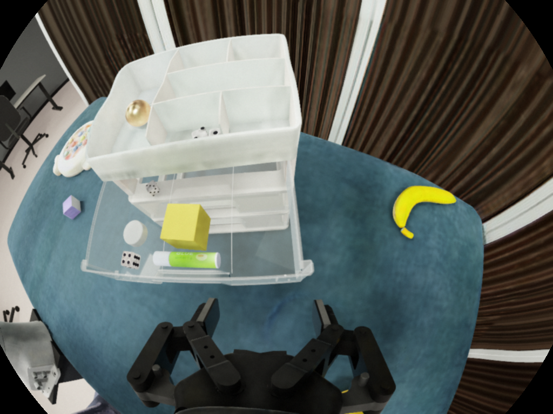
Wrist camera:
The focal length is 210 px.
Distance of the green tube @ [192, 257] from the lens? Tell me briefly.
I'd say 180 millimeters.
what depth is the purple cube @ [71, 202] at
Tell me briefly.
Maybe 335 millimeters.
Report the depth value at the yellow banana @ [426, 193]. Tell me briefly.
It's 341 millimeters away.
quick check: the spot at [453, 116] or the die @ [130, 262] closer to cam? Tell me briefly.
Going with the die @ [130, 262].
